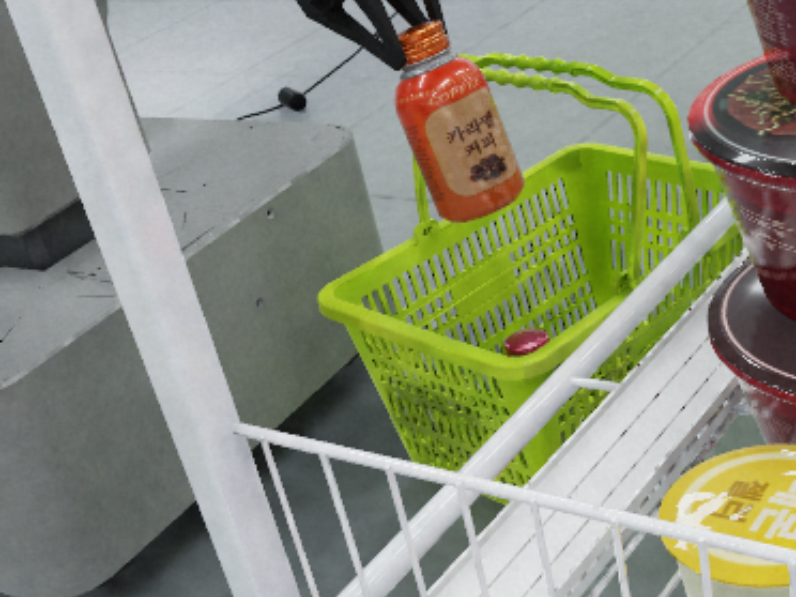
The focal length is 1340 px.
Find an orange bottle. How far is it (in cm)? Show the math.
Position in the image: (441, 103)
Opposite edges: (425, 60), (489, 213)
Size in the image = sqrt((489 - 425)^2 + (213 - 60)^2) = 166 px
True size ≈ 11.0 cm
Depth = focal length * true size / size in the image = 1340 * 11.0 / 166 = 88.8 cm
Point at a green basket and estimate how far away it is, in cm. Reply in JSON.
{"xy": [585, 170], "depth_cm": 129.4}
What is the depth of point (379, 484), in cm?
120.5
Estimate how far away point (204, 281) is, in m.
1.103
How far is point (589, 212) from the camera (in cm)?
131.3
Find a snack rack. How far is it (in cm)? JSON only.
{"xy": [268, 589], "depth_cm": 41.8}
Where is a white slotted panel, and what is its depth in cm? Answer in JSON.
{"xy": [692, 446], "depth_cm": 50.0}
